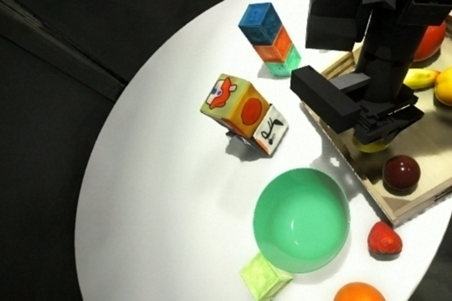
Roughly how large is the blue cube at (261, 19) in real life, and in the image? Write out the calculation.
Real size: about 8.7 cm
Endpoints: (251, 43), (270, 2)
Size in the image = sqrt((270 - 251)^2 + (43 - 2)^2) = 45 px
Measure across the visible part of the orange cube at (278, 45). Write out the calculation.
Real size: about 7.4 cm
Endpoints: (261, 58), (290, 38)
Size in the image = sqrt((290 - 261)^2 + (58 - 38)^2) = 35 px
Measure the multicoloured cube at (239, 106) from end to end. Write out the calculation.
Real size: about 10.5 cm
Endpoints: (211, 89), (262, 119)
Size in the image = sqrt((262 - 211)^2 + (119 - 89)^2) = 59 px
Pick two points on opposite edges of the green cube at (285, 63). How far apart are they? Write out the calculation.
Real size: about 7.6 cm
Endpoints: (271, 73), (299, 54)
Size in the image = sqrt((299 - 271)^2 + (73 - 54)^2) = 34 px
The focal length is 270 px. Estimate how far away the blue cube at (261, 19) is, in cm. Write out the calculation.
Depth = focal length * real size / size in the image = 270 * 8.7 / 45 = 52.2 cm
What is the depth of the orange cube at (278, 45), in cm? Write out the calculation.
Depth = focal length * real size / size in the image = 270 * 7.4 / 35 = 57.1 cm
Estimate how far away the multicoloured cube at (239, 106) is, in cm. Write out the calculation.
Depth = focal length * real size / size in the image = 270 * 10.5 / 59 = 48.1 cm
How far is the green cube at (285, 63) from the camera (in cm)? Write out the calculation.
Depth = focal length * real size / size in the image = 270 * 7.6 / 34 = 60.4 cm
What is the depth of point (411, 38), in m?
0.27
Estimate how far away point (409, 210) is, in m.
0.37
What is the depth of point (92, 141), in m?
0.96
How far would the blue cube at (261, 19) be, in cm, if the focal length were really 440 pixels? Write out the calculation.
Depth = focal length * real size / size in the image = 440 * 8.7 / 45 = 85.1 cm
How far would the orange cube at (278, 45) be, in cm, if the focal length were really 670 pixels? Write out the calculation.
Depth = focal length * real size / size in the image = 670 * 7.4 / 35 = 141.7 cm
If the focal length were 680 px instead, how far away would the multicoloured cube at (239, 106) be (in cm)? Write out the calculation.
Depth = focal length * real size / size in the image = 680 * 10.5 / 59 = 121.0 cm
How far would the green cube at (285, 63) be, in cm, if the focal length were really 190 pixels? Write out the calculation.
Depth = focal length * real size / size in the image = 190 * 7.6 / 34 = 42.5 cm
